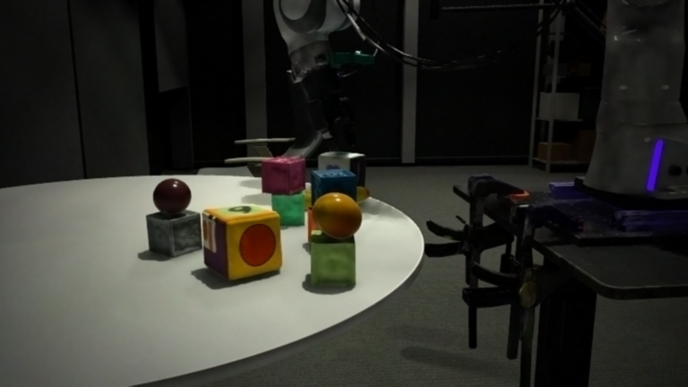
(1) Let's figure out how wide the pink block @ [282, 176] is. Report lengths in inches. Tell me briefly.
Solution: 2.9 in wide.
(2) How wide must the gripper open to fit around the dark red ball @ [173, 196], in inches? Answer in a sentence.
Solution: It measures about 2.0 in.
(3) What's the distance to the grey block @ [187, 223] from the camera position, in inches? Tell me briefly.
Solution: Depth: 32.7 in.
(4) At what distance from the camera does the dark red ball @ [173, 196] appear, in inches? Tell me briefly.
Solution: Approximately 31.8 in.
